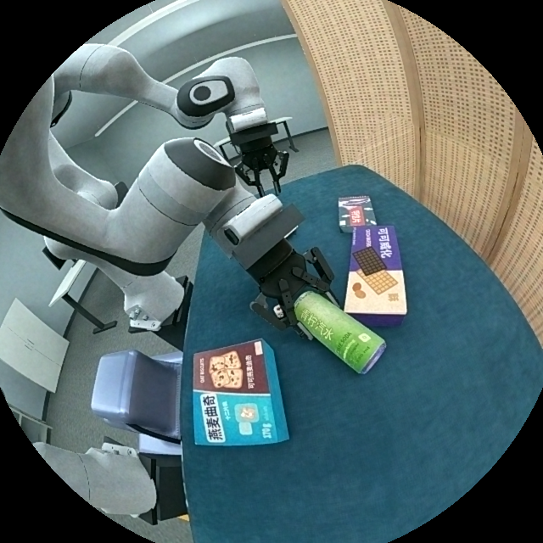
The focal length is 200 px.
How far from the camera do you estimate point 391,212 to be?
477 millimetres

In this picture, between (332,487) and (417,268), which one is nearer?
(332,487)

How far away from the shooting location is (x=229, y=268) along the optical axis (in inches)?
21.36

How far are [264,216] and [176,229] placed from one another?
0.310 ft

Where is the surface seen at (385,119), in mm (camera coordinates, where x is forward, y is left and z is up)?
(659, -536, 715)

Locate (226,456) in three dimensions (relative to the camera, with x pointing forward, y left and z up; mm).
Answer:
(227, 74, -301)

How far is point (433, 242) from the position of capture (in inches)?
14.39

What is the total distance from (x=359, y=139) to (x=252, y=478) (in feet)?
4.247

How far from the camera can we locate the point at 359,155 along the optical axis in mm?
918

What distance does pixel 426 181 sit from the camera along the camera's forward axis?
0.723 meters

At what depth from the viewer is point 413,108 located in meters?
0.520

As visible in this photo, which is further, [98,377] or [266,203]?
[98,377]

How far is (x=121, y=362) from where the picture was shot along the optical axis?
396mm

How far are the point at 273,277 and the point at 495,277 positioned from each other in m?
0.473

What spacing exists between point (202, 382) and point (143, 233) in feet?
0.785

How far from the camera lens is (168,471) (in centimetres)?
23.2

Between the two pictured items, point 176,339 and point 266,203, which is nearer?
point 266,203
